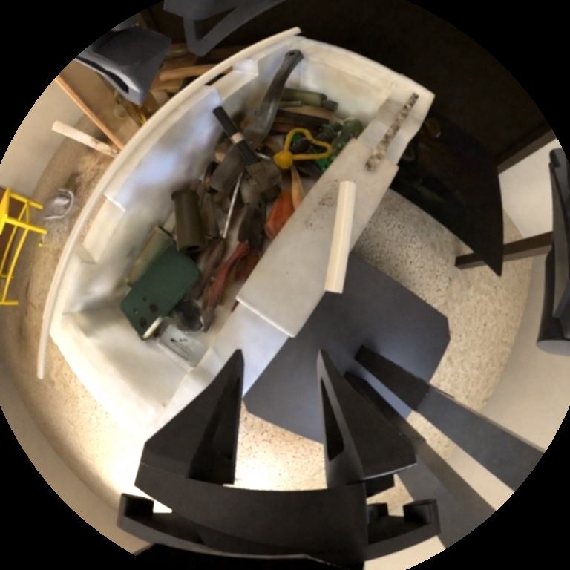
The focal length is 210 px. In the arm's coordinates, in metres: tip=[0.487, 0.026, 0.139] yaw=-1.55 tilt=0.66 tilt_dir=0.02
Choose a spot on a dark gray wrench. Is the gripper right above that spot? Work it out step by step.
Dark gray wrench: at (269, 113)
Where the gripper would land: (282, 328)
Error right in the picture ~ -0.025 m
Error up in the picture ~ 0.355 m
Picture right, in the arm's axes = (cos(yaw), sin(yaw)) = (cos(-1.55), sin(-1.55)) = (0.021, -1.000)
Picture up, in the arm's axes = (-sin(yaw), cos(yaw)) = (1.000, 0.021)
Move = error right * picture right + error up * picture up = -0.025 * (0.021, -1.000) + 0.355 * (1.000, 0.021) = (0.354, 0.032) m
Target = tip + move = (0.487, 0.026) + (0.354, 0.032) = (0.841, 0.058) m
Length of the move = sqrt(0.354**2 + 0.032**2) = 0.355 m
Lined up (within 0.02 m)? 0.355 >= 0.02, so no
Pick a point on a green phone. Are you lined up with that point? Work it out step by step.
Green phone: at (143, 312)
Where the gripper would land: (282, 328)
Error right in the picture ~ -0.233 m
Error up in the picture ~ 0.006 m
Picture right, in the arm's axes = (cos(yaw), sin(yaw)) = (cos(-1.55), sin(-1.55)) = (0.021, -1.000)
Picture up, in the arm's axes = (-sin(yaw), cos(yaw)) = (1.000, 0.021)
Move = error right * picture right + error up * picture up = -0.233 * (0.021, -1.000) + 0.006 * (1.000, 0.021) = (0.001, 0.233) m
Target = tip + move = (0.487, 0.026) + (0.001, 0.233) = (0.488, 0.259) m
Length of the move = sqrt(0.001**2 + 0.233**2) = 0.233 m
Lined up (within 0.02 m)? 0.233 >= 0.02, so no
